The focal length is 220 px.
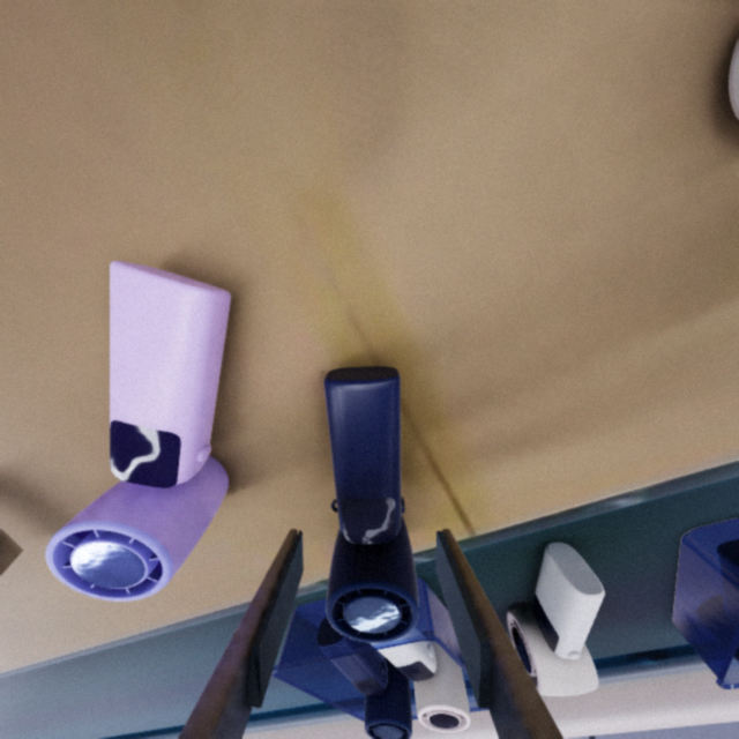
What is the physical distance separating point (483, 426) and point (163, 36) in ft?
0.715

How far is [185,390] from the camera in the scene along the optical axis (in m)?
0.095

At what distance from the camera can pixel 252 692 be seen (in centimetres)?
6.3

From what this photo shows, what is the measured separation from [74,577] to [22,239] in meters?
0.160

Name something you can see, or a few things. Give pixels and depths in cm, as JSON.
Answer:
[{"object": "dark blue handheld fan", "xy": [373, 507], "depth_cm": 11.7}, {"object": "light purple handheld fan", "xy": [161, 340], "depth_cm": 8.6}, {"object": "white fan", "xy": [564, 614], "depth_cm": 17.9}]

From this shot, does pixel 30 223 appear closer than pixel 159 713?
Yes

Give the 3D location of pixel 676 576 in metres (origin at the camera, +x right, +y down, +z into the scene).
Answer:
(0.315, 0.213, 0.221)

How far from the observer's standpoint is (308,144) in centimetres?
8.5

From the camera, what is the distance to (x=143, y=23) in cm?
7.2

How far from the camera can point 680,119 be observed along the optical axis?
0.268ft

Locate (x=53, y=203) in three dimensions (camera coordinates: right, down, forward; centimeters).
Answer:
(-13.5, -7.1, 9.2)

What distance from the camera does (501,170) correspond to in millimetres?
88

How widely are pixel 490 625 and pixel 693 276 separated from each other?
175 millimetres

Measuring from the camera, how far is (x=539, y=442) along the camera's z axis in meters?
0.144

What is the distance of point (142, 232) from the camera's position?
0.316 feet

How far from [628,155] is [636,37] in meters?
0.033

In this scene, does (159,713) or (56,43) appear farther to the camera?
(159,713)
